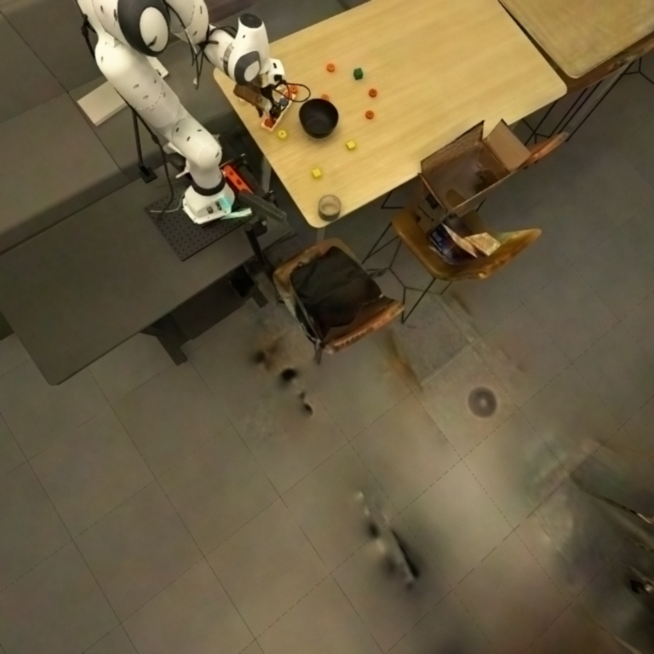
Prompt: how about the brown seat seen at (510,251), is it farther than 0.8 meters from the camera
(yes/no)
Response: Yes

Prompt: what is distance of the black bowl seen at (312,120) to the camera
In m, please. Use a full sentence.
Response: Seen from the camera, the black bowl seen at (312,120) lies at a depth of 1.2 meters.

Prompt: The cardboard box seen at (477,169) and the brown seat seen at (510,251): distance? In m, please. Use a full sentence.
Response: The distance of the cardboard box seen at (477,169) from the brown seat seen at (510,251) is about 0.5 meters.

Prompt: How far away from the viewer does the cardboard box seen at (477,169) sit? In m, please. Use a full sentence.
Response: The cardboard box seen at (477,169) lies at roughly 1.4 meters from the camera.

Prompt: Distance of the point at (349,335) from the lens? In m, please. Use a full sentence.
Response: Measured from the camera, the point at (349,335) is 1.1 meters away.

